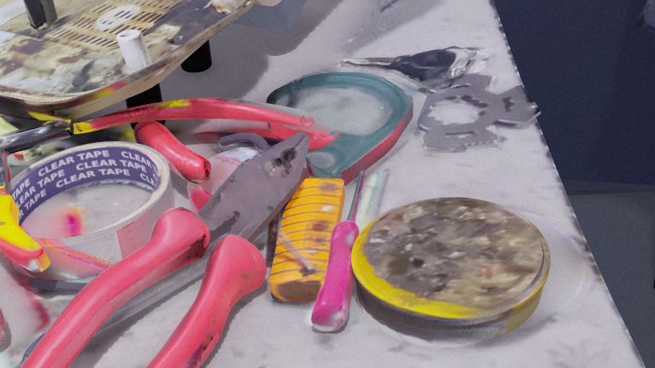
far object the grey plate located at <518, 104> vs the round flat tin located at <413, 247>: the grey plate
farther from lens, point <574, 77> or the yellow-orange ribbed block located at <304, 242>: point <574, 77>
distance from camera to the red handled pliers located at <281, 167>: 0.457m
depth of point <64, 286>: 0.423m
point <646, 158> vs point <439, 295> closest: point <439, 295>
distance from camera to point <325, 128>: 0.526m
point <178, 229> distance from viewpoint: 0.403m
